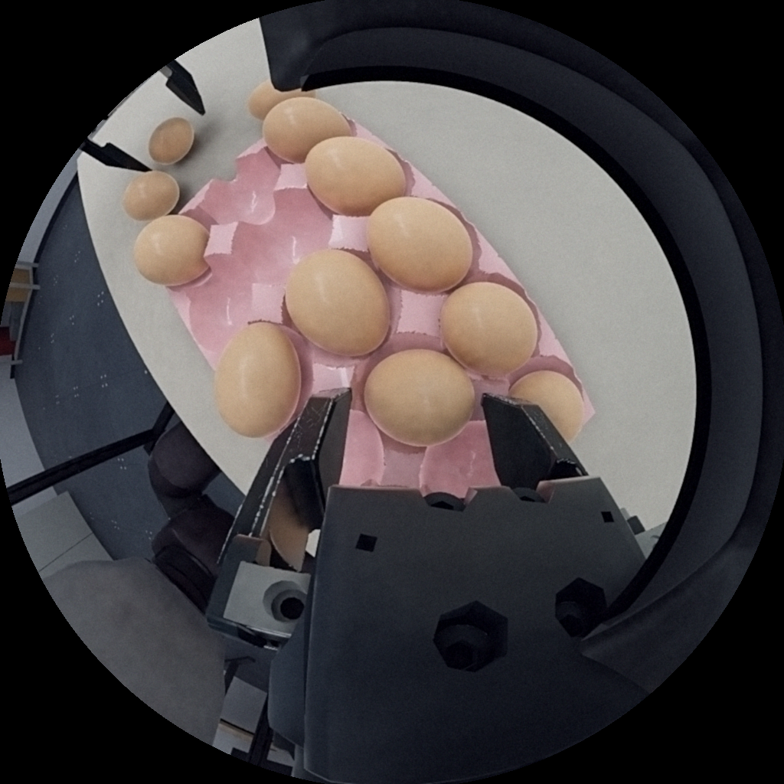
Operator: How far is the brown egg at (432, 387) from me, looking through this camera?
a) 9.1 cm b) 4.8 cm
Robot: a) 9.1 cm
Operator: What's the actual width across the brown egg at (432, 387)?
a) 4.3 cm b) 12.7 cm c) 6.2 cm d) 8.8 cm
Robot: a) 4.3 cm
